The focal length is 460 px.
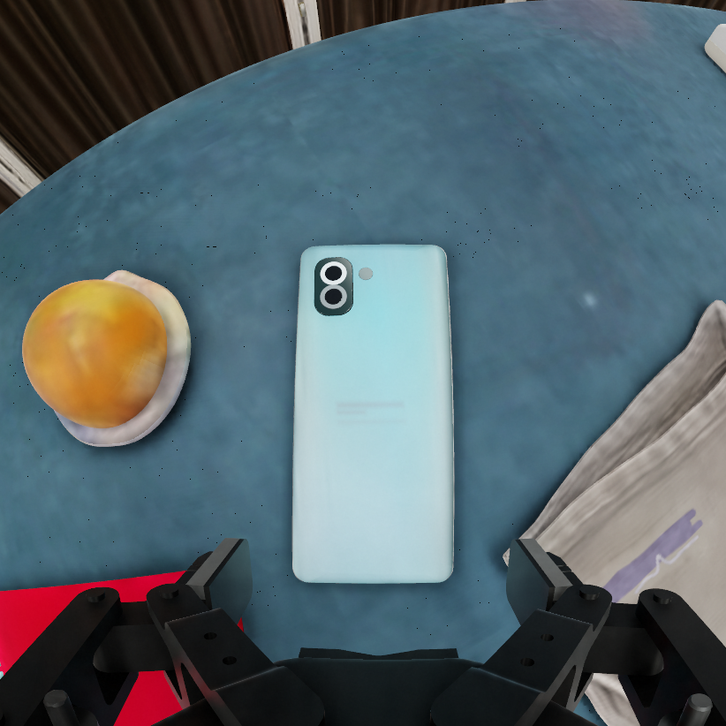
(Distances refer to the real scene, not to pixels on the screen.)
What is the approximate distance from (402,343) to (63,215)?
241 mm

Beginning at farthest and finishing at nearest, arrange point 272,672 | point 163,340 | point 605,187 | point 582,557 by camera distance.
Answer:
point 605,187 > point 163,340 > point 582,557 > point 272,672

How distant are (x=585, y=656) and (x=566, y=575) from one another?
4.1 cm

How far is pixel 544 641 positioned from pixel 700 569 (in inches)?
7.40

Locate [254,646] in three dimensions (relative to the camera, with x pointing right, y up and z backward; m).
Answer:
(-0.019, -0.048, -0.067)

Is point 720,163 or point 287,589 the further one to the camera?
point 720,163

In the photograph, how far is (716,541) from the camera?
17.9 centimetres

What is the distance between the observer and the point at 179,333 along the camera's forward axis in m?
0.21

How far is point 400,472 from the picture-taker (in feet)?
0.64

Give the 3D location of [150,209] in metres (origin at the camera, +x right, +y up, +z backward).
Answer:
(-0.126, 0.097, -0.250)

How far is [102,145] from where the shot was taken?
0.27 metres

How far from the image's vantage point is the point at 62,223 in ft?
0.83

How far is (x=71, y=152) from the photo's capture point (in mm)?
700

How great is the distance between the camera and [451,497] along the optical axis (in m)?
0.19

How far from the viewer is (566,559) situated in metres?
0.18

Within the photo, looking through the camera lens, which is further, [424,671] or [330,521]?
[330,521]

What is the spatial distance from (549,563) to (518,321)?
0.453ft

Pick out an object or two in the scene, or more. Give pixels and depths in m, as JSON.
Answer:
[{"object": "white box", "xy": [717, 57], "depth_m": 0.288}, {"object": "orange brown bun", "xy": [99, 368], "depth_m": 0.175}, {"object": "light blue smartphone", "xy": [361, 354], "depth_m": 0.211}]
